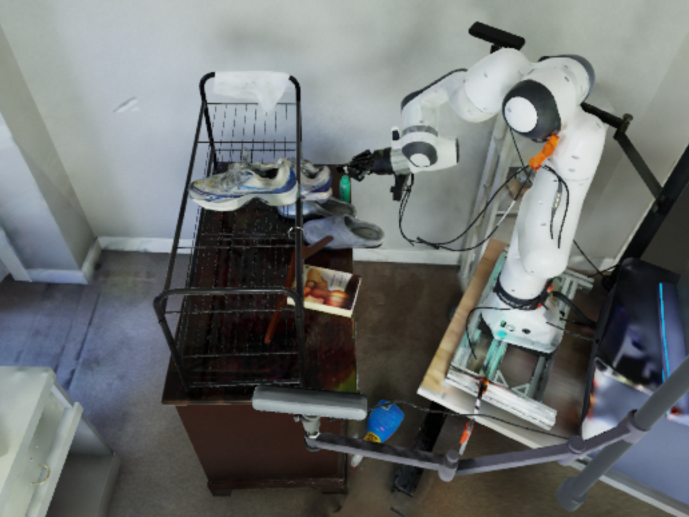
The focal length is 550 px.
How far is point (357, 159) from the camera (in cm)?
155.3
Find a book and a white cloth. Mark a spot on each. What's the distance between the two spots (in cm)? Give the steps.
Book: at (323, 294), depth ≈ 155.7 cm
White cloth: at (238, 83), depth ≈ 160.2 cm
Gap in the image plane ≈ 66.5 cm
Depth gap = 160.2 - 155.7 = 4.5 cm
Total distance = √(gap in the image plane² + depth gap²) = √(66.5² + 4.5²) = 66.7 cm
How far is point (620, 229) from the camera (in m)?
2.575
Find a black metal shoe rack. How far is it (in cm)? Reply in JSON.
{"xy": [159, 310], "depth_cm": 110.8}
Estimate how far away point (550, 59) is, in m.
1.074
